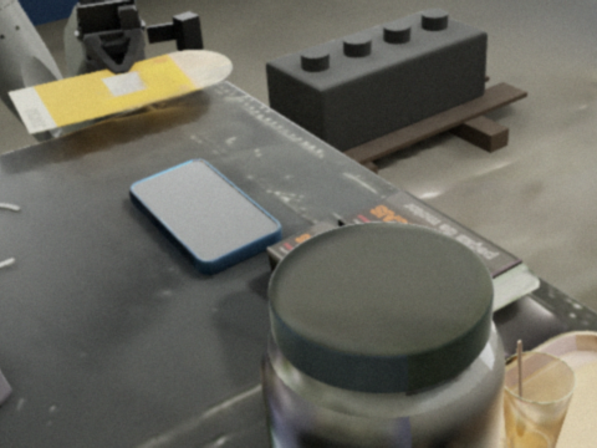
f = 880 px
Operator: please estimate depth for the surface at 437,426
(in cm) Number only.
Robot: 32.9
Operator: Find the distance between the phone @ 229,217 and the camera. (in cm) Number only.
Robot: 74.8
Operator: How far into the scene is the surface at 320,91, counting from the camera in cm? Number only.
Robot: 281.9
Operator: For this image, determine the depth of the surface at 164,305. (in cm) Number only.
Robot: 67.6
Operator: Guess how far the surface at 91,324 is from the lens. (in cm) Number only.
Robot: 66.4
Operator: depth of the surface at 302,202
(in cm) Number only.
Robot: 78.1
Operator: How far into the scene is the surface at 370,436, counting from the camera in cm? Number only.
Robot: 32.8
